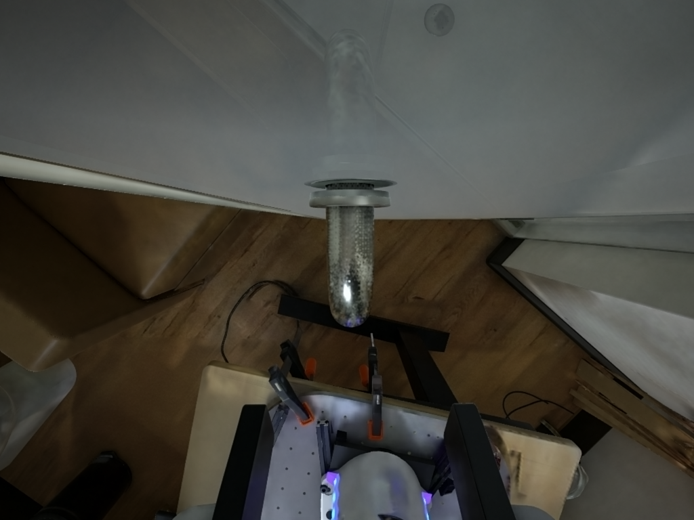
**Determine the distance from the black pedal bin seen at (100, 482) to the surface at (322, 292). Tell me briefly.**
About 3.9 ft apart.

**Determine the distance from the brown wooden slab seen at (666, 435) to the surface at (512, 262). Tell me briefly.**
About 2.3 ft apart.

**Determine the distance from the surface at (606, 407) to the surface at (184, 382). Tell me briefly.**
About 5.6 ft apart.

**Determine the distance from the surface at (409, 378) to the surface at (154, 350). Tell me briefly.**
About 3.6 ft apart.

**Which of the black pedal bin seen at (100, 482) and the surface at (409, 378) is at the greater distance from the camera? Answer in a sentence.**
My answer is the black pedal bin seen at (100, 482).

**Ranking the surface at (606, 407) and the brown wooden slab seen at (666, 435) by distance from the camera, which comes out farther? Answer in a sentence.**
It would be the surface at (606, 407).

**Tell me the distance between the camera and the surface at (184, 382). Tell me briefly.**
4.5 ft.

